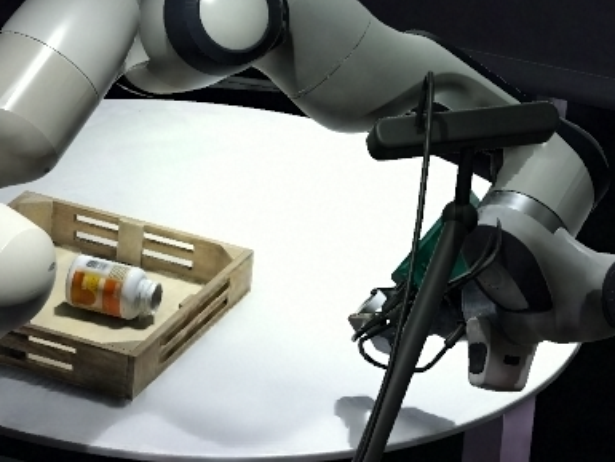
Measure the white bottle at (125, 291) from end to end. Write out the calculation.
Actual span ≈ 10.3 cm
Opposite edges: (67, 277), (160, 300)
Span in pixels = √((160 − 67)² + (300 − 277)²) = 96 px
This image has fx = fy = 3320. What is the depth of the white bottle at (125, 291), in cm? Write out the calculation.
Distance from the camera = focal length × actual span / span in pixels = 3320 × 10.3 / 96 = 356.2 cm
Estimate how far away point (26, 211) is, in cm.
368.3
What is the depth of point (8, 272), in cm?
279.6
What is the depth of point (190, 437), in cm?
333.0
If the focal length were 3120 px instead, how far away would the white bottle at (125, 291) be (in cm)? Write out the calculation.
Distance from the camera = focal length × actual span / span in pixels = 3120 × 10.3 / 96 = 334.8 cm
